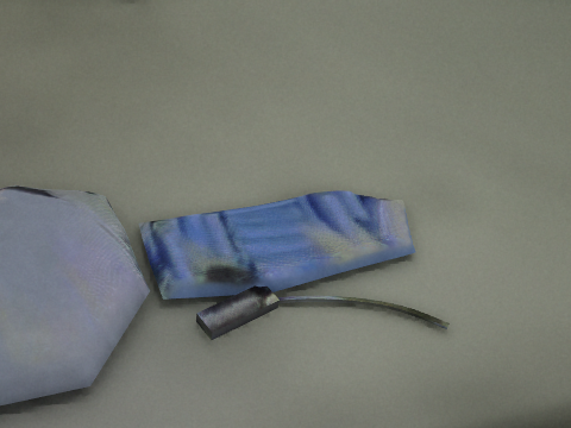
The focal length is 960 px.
Question: what depth is the thin grey cable located at x=351, y=300 at
(A) 75.2 cm
(B) 37.7 cm
Answer: (A) 75.2 cm

Question: How far is point x=82, y=255 from me, looking through this camera?
(A) 69.5 cm
(B) 119.5 cm
(C) 40.4 cm
(D) 23.5 cm
Answer: (A) 69.5 cm

Question: please estimate depth for the blue cloth located at x=207, y=260
(A) 74.3 cm
(B) 134.9 cm
Answer: (A) 74.3 cm

Question: Find which of point x=11, y=309 and point x=391, y=206 lies farther from the camera.
(A) point x=11, y=309
(B) point x=391, y=206
Answer: (B) point x=391, y=206

Question: What's the z-distance of point x=38, y=209 from the camera?
(A) 154.5 cm
(B) 15.5 cm
(C) 71.8 cm
(D) 33.4 cm
Answer: (C) 71.8 cm

